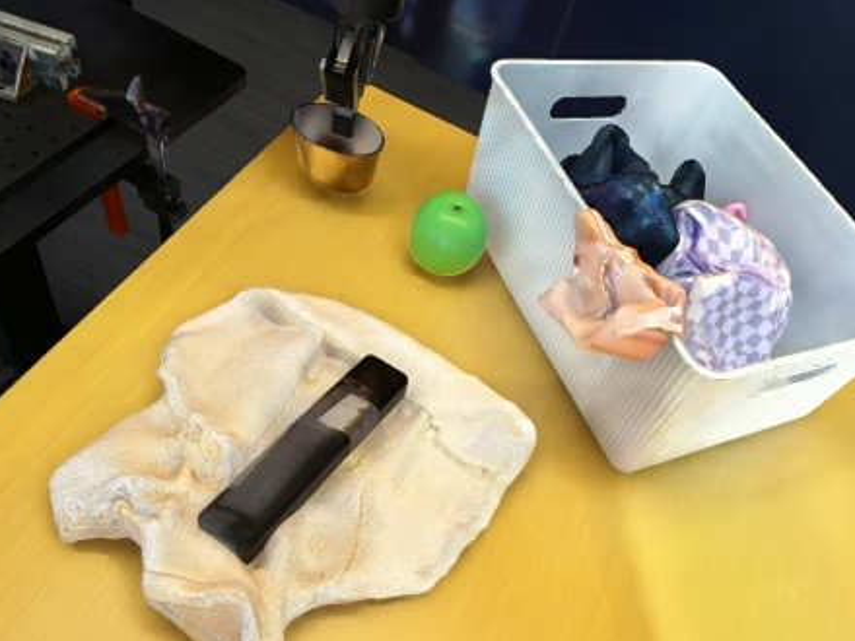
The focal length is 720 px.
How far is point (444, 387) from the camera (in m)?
0.64
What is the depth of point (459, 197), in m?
0.70
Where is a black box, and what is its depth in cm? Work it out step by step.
Pixel: (306, 459)
Edges: (283, 433), (329, 475)
Span in pixels = sqrt((329 - 283)**2 + (475 - 433)**2) = 62 px
Actual span ~ 4.7 cm
Depth = focal length * actual span / span in pixels = 720 * 4.7 / 62 = 54.6 cm
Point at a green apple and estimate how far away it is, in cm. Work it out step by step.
Pixel: (438, 226)
Edges: (447, 190), (447, 275)
Span in pixels = 275 - 190 = 85 px
Actual span ~ 8.0 cm
Depth = focal length * actual span / span in pixels = 720 * 8.0 / 85 = 67.8 cm
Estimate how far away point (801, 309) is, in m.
0.76
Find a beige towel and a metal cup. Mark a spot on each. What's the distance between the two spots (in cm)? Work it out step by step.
Beige towel: at (135, 467), depth ~ 50.1 cm
Metal cup: at (321, 150), depth ~ 69.5 cm
Difference across the image ~ 30.6 cm
Depth difference = 69.5 - 50.1 = 19.4 cm
Straight-line distance = sqrt(difference across the image**2 + depth difference**2) = sqrt(30.6**2 + 19.4**2) = 36.2 cm
